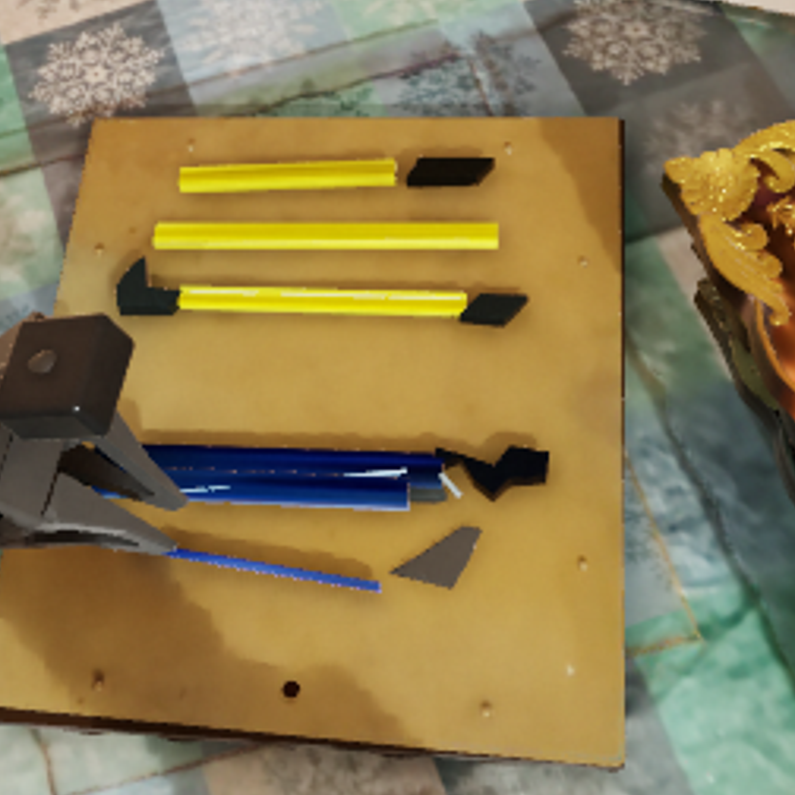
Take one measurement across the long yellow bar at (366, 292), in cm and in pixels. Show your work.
True size ≈ 21.0 cm
Edge pixels: (117, 284), (529, 298)
Size in the image = √((529 − 117)² + (298 − 284)²) = 412 px
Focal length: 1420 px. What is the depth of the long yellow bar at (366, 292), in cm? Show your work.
Depth = focal length × true size ÷ size in the image = 1420 × 21.0 ÷ 412 = 72.4 cm
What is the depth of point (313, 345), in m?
0.717
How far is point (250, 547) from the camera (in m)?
0.668
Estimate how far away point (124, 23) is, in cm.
86.9
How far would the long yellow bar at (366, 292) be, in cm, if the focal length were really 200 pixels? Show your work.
Depth = focal length × true size ÷ size in the image = 200 × 21.0 ÷ 412 = 10.2 cm
